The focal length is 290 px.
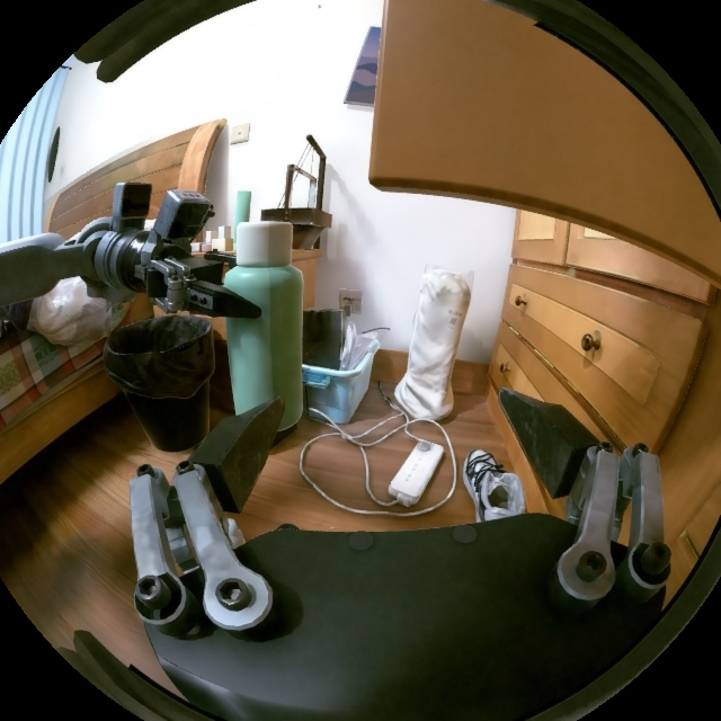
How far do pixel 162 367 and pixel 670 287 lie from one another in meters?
0.843

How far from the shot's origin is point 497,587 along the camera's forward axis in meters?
0.032

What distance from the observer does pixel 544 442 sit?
81mm

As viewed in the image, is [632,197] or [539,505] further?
[539,505]

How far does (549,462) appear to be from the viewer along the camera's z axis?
0.251 ft

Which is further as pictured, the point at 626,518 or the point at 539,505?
the point at 539,505

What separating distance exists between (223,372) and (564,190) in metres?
0.831

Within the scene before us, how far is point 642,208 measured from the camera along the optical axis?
7.5 centimetres

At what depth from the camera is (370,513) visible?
0.515m

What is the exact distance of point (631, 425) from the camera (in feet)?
0.854

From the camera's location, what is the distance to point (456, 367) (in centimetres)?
102.7

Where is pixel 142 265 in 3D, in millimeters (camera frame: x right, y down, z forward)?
(-200, -87, 203)

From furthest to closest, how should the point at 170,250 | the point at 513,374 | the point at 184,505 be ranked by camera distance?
1. the point at 513,374
2. the point at 170,250
3. the point at 184,505

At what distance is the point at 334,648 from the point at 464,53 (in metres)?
0.199

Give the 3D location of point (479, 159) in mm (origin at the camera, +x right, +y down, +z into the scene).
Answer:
(51, -87, 97)

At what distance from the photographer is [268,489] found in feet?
1.871

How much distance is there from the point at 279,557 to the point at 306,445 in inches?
27.65

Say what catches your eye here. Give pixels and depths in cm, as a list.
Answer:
- black waste bin (141, 359): 46.5 cm
- tall white column (439, 291): 71.3 cm
- white power strip (406, 486): 57.7 cm
- green bottle (265, 350): 20.4 cm
